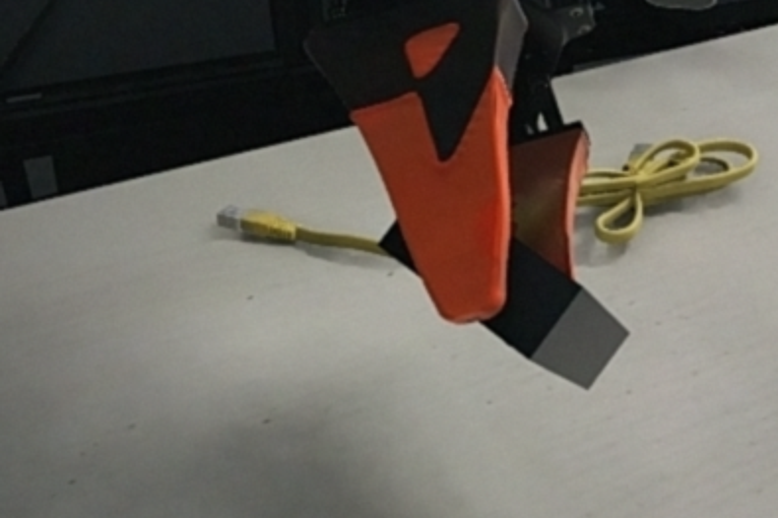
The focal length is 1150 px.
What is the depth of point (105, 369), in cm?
45.7
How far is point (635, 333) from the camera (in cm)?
47.2
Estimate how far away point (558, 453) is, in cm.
41.0
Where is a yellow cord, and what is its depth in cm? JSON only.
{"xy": [621, 186], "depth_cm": 54.4}
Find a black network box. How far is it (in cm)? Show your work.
Pixel: (560, 308)
Edge pixels: (520, 353), (573, 279)
Apparent span = sqrt((573 - 520)^2 + (353 - 279)^2) = 91 px
Actual span: about 2.3 cm
Distance from the camera = focal length * actual span / apparent span = 1150 * 2.3 / 91 = 29.1 cm
